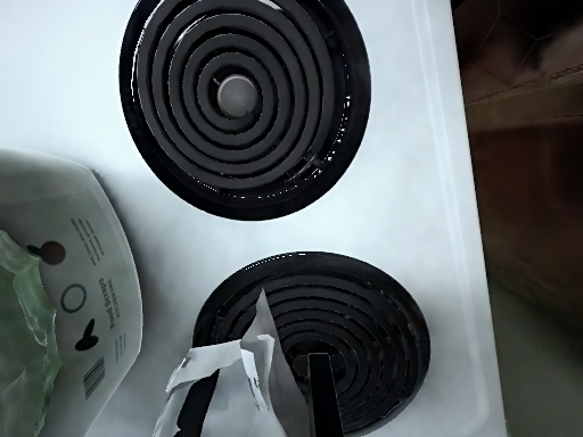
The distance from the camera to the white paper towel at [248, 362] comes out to 0.063 m.
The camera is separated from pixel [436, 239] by 0.214 m.
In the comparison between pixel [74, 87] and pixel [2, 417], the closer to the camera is pixel [2, 417].
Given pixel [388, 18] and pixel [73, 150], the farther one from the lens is pixel [73, 150].
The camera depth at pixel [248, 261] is 0.225 m.
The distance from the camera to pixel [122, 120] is 0.194 m.
